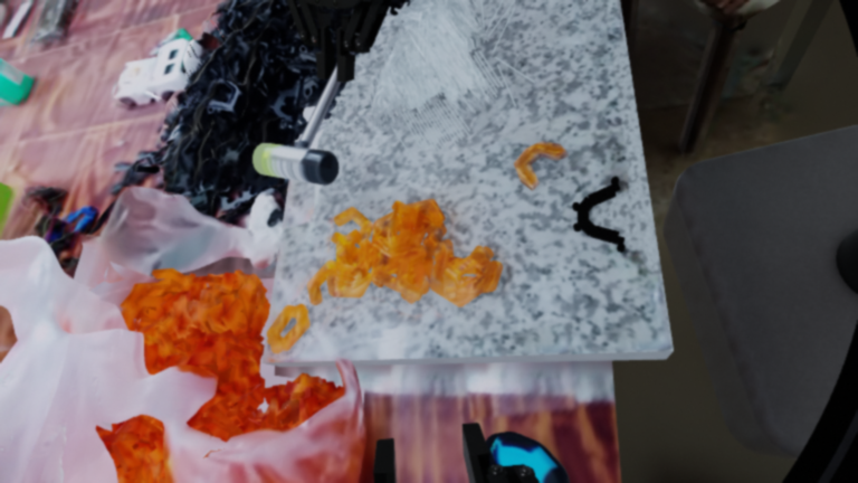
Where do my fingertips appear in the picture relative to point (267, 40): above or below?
below

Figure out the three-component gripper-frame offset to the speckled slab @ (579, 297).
0.109 m right / 0.022 m up / 0.110 m forward

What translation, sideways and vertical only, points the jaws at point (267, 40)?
0.136 m left / 0.216 m up

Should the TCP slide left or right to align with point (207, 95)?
left

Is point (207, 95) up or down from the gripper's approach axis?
up

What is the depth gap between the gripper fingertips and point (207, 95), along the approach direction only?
about 0.358 m

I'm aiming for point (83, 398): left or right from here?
left

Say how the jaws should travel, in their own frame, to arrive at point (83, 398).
0.208 m left / 0.032 m down / 0.101 m forward

